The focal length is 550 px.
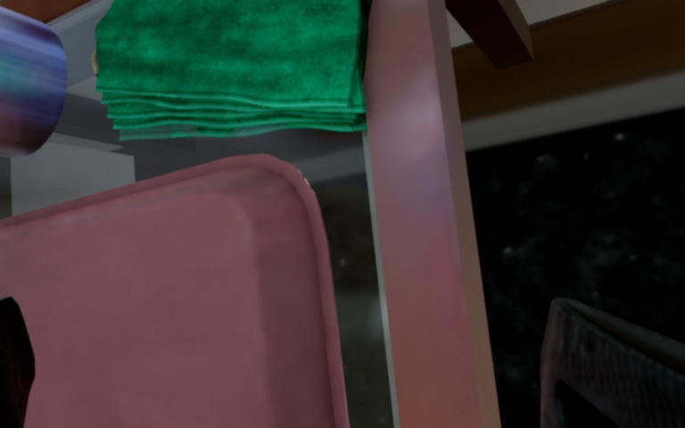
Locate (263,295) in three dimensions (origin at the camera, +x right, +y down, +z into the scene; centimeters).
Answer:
(-4.2, 4.4, 29.2)

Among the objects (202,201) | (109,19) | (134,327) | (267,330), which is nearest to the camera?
(267,330)

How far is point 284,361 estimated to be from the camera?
0.291 meters

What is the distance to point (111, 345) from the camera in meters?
0.342

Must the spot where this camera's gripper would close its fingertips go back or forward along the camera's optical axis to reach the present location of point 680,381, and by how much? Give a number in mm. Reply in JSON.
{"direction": "back", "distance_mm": 33}

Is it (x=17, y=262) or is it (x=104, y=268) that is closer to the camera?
(x=104, y=268)

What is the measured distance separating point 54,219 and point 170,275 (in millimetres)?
144

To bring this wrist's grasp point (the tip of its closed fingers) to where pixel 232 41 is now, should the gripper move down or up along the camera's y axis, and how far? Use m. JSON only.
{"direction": "up", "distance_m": 0.129}

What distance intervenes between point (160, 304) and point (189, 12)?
0.193 metres

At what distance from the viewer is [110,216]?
35.2cm

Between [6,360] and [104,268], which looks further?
[104,268]

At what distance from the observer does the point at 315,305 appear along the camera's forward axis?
30.7 centimetres

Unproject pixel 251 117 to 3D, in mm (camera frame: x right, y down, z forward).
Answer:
(-57, -61, 346)

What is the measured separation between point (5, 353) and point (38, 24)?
1.475 ft

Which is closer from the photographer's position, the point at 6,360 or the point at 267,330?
the point at 6,360

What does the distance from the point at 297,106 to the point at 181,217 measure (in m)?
0.094

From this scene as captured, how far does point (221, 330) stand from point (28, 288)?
18.0cm

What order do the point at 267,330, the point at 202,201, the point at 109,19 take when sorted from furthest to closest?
1. the point at 109,19
2. the point at 202,201
3. the point at 267,330

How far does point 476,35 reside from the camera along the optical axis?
22.49 inches

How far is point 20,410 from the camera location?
0.259 feet

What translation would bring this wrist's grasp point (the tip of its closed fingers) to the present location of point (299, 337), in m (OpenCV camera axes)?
(-0.014, 0.049, 0.218)

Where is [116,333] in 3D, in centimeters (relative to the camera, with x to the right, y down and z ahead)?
(-14.1, 7.5, 34.1)

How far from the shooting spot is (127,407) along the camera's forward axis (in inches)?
13.08

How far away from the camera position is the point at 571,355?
6.9 centimetres

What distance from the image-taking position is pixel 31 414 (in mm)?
378

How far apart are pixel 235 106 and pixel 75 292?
0.163 meters

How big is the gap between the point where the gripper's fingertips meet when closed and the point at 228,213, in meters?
0.228
